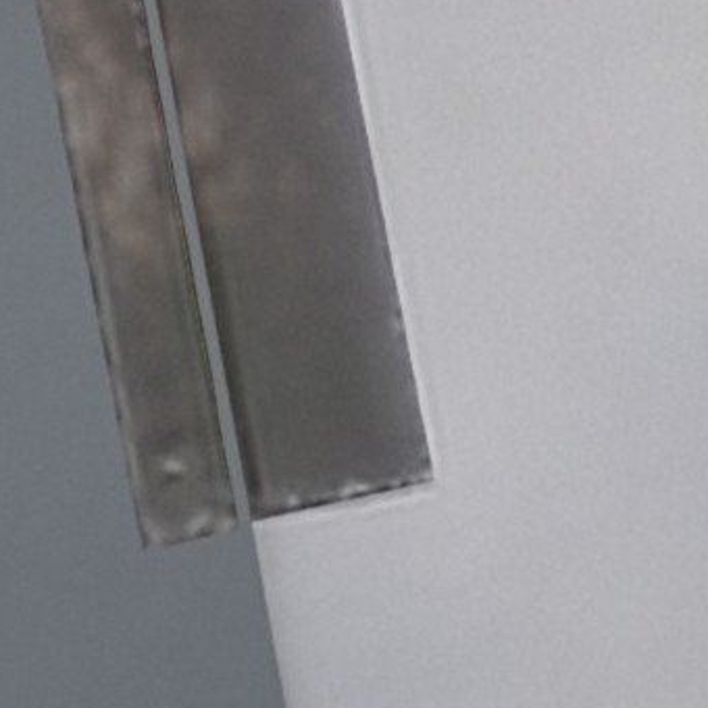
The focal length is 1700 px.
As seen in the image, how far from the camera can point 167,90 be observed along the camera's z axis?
23.7 centimetres

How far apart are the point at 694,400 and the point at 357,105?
7.9 cm

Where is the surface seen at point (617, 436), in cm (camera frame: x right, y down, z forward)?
(4.3, 1.3, 27.9)

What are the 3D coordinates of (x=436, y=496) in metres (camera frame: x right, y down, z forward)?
(0.012, 0.022, 0.260)

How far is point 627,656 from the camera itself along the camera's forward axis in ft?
0.91

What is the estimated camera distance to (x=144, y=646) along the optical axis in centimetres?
23.0

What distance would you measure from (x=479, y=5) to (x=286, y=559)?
0.09 meters

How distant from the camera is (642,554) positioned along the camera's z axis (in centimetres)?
28.0

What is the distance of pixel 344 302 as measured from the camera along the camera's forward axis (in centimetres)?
25.3

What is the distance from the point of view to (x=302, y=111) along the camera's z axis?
9.90 inches

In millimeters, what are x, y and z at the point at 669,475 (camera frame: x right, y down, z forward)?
(52, 20, 284)

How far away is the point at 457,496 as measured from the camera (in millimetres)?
262

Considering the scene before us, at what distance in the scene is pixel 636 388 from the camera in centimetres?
28.2

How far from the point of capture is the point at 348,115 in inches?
10.06
